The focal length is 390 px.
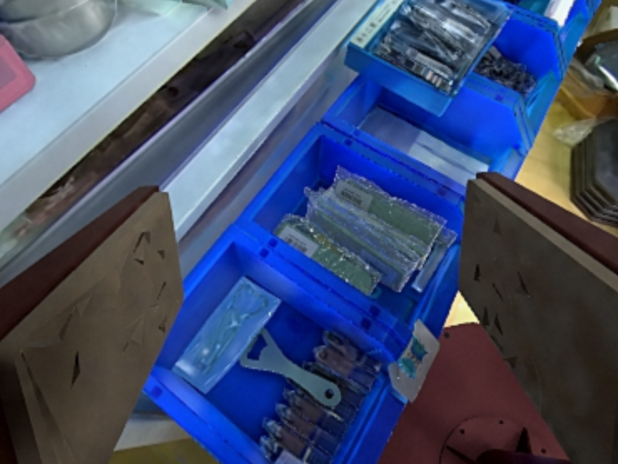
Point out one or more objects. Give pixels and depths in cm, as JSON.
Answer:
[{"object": "blue bin", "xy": [318, 166], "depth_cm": 38.2}]

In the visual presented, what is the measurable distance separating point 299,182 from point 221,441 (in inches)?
8.07

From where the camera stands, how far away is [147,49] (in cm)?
22.6

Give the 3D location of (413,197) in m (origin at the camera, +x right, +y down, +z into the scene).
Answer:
(0.090, -0.035, 0.341)

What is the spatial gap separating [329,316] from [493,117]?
0.821 ft

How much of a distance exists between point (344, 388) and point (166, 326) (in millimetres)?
283

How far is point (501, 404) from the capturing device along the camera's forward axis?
0.939 m

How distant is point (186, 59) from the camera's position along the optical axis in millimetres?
250

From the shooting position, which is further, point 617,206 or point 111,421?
point 617,206

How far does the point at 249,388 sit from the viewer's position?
335 mm

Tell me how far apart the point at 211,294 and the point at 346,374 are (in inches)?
4.81

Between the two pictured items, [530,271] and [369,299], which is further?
[369,299]

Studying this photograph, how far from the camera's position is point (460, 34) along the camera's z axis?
13.99 inches

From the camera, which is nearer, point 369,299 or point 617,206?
point 369,299

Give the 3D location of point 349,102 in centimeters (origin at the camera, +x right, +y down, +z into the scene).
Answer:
(3.9, -12.7, 35.7)

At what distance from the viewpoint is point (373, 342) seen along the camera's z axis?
29.1cm

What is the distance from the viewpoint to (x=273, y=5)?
2.236 feet

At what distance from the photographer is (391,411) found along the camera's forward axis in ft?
1.006
